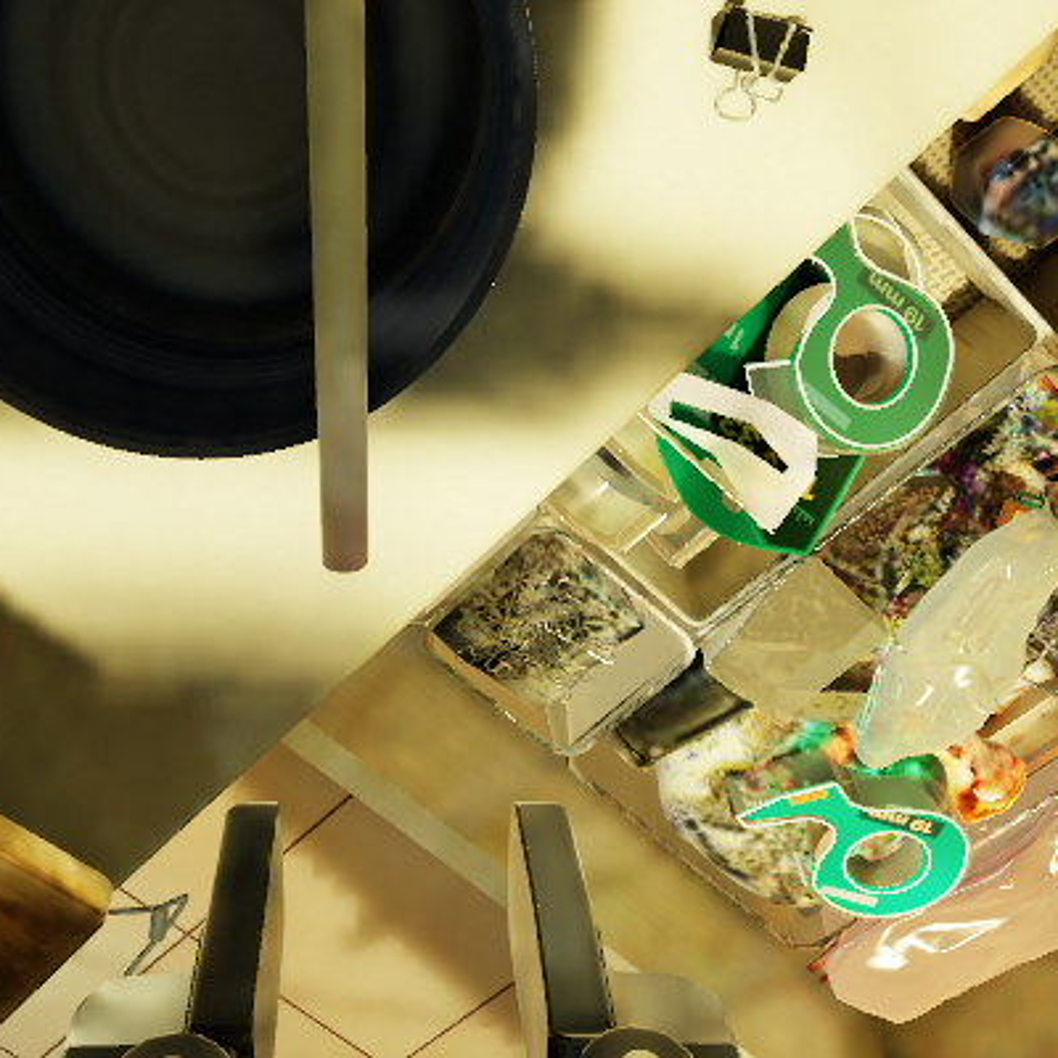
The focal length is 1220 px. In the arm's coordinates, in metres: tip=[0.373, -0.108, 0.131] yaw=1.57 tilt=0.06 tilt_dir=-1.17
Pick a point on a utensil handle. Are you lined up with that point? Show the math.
Utensil handle: at (345, 469)
Going straight down, the gripper lands at: (420, 492)
Offset right in the picture ≈ -0.011 m
Offset up in the picture ≈ 0.031 m
Picture right, in the arm's axes = (cos(yaw), sin(yaw)) = (cos(1.57), sin(1.57)) = (0.001, 1.000)
Picture up, in the arm's axes = (-sin(yaw), cos(yaw)) = (-1.000, 0.001)
Move = offset right × picture right + offset up × picture up = -0.011 × (0.001, 1.000) + 0.031 × (-1.000, 0.001) = (-0.031, -0.011) m
New position = tip + move = (0.373, -0.108) + (-0.031, -0.011) = (0.342, -0.119) m
Length of the move = √((-0.031)² + (-0.011)²) = 0.033 m
Lined up (within 0.02 m)? 0.033 ≥ 0.02, so no
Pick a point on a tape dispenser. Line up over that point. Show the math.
Tape dispenser: at (913, 866)
Going straight down, the gripper lands at: (420, 492)
Offset right in the picture ≈ 0.191 m
Offset up in the picture ≈ -0.218 m
Picture right, in the arm's axes = (cos(yaw), sin(yaw)) = (cos(1.57), sin(1.57)) = (0.001, 1.000)
Picture up, in the arm's axes = (-sin(yaw), cos(yaw)) = (-1.000, 0.001)
Move = offset right × picture right + offset up × picture up = 0.191 × (0.001, 1.000) + (-0.218) × (-1.000, 0.001) = (0.218, 0.191) m
New position = tip + move = (0.373, -0.108) + (0.218, 0.191) = (0.591, 0.083) m
Length of the move = √(0.218² + 0.191²) = 0.290 m
Lined up to begin with (within 0.02 m)? 0.290 ≥ 0.02, so no
